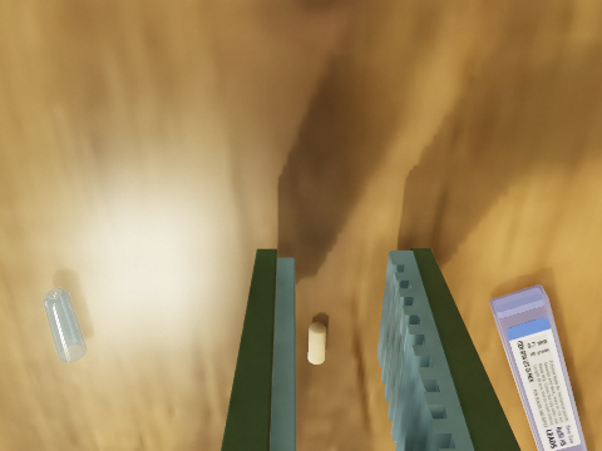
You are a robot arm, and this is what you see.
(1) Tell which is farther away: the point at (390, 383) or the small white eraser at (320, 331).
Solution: The small white eraser at (320, 331) is the farther one.
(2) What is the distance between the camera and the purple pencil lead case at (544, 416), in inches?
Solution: About 5.0 inches.
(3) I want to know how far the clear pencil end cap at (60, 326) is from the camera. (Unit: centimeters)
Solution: About 10.9 centimeters from the camera.
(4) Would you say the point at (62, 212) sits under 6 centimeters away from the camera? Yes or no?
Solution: No.
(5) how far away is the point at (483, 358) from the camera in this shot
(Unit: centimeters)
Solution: I'd say 12.5 centimeters.
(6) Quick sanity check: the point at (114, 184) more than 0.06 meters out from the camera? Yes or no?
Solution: Yes.
